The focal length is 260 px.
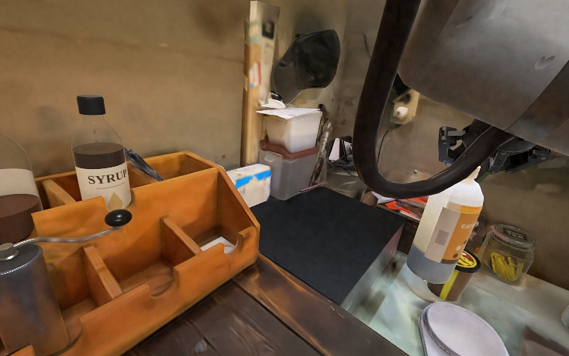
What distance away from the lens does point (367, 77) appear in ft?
0.670

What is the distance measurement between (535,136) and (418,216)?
1.988 ft

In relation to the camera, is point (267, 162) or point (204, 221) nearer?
point (204, 221)

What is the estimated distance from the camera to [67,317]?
356 mm

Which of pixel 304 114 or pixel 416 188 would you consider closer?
pixel 416 188

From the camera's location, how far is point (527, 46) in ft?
0.538

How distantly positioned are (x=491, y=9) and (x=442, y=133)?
24.2cm

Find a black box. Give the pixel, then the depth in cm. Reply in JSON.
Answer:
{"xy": [356, 238], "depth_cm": 63.6}

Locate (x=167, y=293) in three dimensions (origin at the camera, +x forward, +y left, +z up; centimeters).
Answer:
(36.0, 16.0, -15.7)

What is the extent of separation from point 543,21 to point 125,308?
1.502ft

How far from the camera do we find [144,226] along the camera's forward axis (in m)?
0.419

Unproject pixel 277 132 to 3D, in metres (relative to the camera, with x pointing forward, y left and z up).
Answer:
(0.687, 0.017, 0.120)

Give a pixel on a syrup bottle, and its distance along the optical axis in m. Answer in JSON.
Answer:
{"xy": [94, 139], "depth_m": 0.345}

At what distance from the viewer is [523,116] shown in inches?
7.18

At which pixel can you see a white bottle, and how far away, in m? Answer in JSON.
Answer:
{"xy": [425, 252], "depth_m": 0.478}

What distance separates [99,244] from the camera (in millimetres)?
374

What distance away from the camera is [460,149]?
40.6 cm

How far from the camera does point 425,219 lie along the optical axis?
478mm

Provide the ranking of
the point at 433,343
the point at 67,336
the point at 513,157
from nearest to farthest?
the point at 67,336 → the point at 513,157 → the point at 433,343

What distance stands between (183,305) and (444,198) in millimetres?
448
